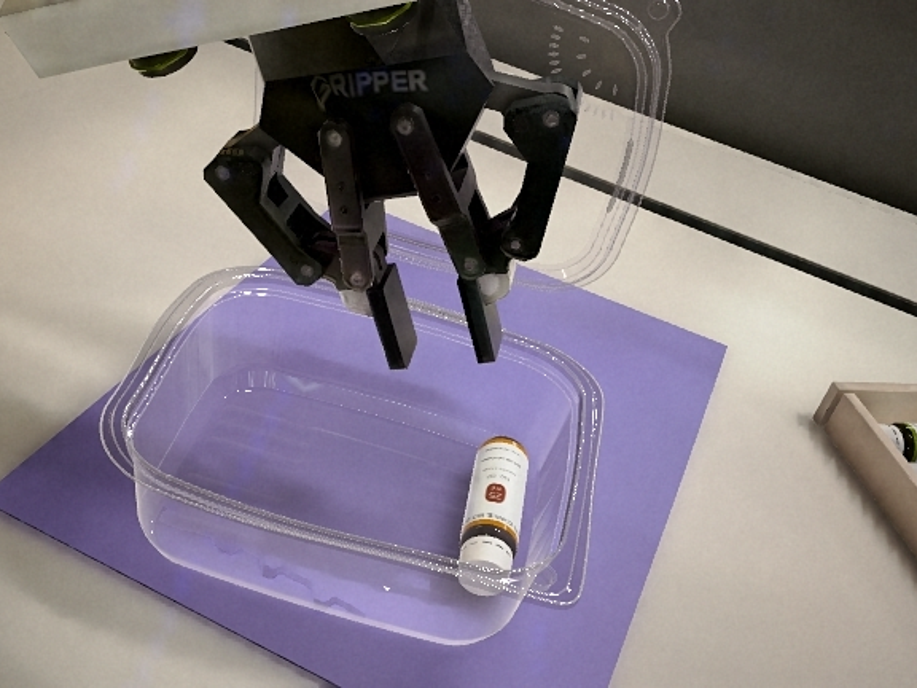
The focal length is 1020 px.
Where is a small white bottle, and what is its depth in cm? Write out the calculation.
Pixel: (487, 515)
Edge pixels: (469, 491), (523, 499)
Apparent size = sqrt((523 - 469)^2 + (499 - 491)^2) = 55 px
Actual size: about 2.3 cm
Depth = focal length * actual size / apparent size = 1020 * 2.3 / 55 = 42.7 cm
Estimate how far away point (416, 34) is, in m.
0.313
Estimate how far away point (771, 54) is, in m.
0.827
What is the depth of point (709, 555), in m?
0.470
